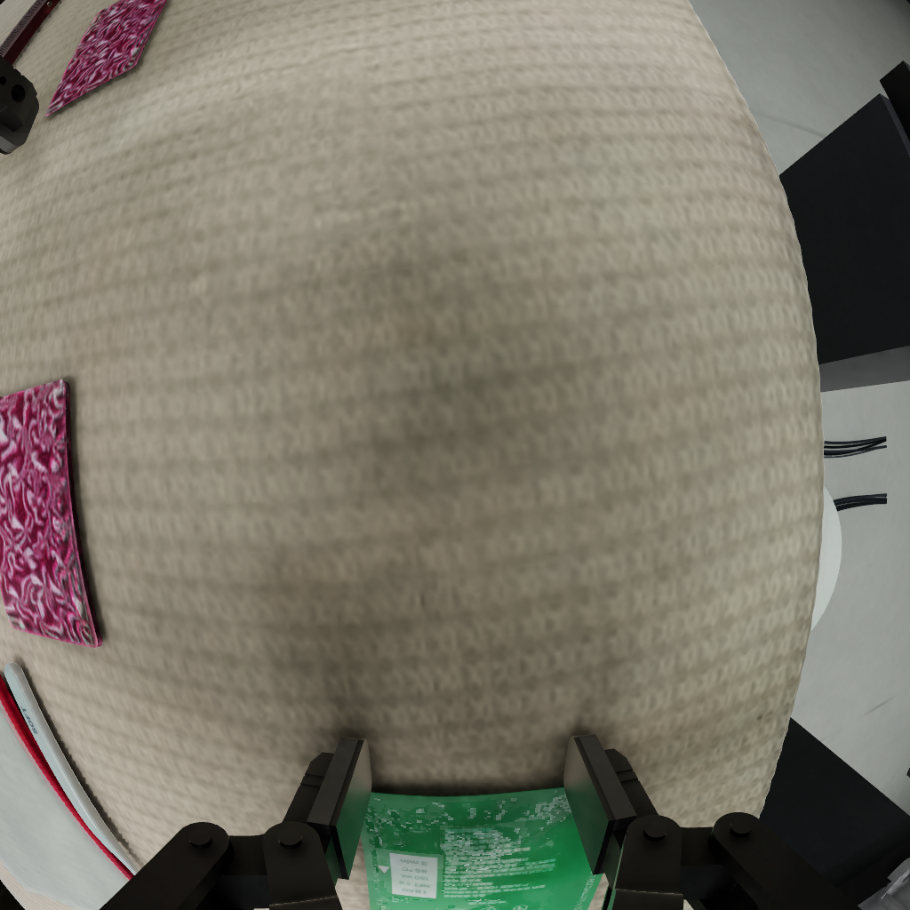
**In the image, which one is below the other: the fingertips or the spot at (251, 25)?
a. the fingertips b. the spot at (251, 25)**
a

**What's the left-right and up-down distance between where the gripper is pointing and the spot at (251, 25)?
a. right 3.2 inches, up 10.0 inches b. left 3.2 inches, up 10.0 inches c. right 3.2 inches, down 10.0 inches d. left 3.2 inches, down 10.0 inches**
b

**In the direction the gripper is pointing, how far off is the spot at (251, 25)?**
0.2 inches

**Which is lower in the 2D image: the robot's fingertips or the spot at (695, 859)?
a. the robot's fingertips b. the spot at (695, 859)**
b

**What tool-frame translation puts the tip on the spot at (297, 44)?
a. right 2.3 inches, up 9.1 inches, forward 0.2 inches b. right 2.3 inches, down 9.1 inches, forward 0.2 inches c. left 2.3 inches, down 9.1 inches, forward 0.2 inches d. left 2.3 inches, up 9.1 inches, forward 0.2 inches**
d

